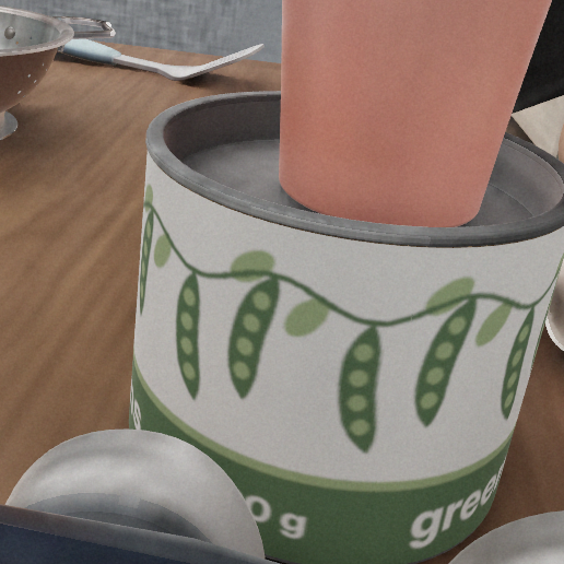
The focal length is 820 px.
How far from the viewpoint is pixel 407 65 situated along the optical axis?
0.107 metres

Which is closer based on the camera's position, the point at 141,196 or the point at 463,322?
the point at 463,322

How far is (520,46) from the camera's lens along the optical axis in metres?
0.111

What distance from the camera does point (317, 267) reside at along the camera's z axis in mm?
103

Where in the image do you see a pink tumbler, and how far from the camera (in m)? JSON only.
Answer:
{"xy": [380, 26], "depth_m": 0.105}

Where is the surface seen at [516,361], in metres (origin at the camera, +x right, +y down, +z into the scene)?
(0.032, 0.010, 0.120)

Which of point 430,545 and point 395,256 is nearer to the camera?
point 395,256

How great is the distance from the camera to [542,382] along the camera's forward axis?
17.9cm

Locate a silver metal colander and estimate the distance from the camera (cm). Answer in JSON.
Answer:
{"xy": [19, 71], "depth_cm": 24.8}

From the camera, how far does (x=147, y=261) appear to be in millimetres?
124

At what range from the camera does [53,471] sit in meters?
0.082

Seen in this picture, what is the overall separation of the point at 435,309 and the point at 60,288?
0.106 m

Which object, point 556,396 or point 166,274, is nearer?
point 166,274

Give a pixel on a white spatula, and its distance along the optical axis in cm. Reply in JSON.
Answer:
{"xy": [90, 54], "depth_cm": 37.7}

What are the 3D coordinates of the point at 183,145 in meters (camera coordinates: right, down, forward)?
(-0.017, -0.023, 0.138)

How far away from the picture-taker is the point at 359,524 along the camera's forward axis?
0.396 feet

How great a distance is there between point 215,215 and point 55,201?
0.136 m

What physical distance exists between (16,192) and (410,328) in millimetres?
158

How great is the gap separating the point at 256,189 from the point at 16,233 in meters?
0.100

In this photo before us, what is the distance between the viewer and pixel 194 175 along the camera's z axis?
10.8 centimetres
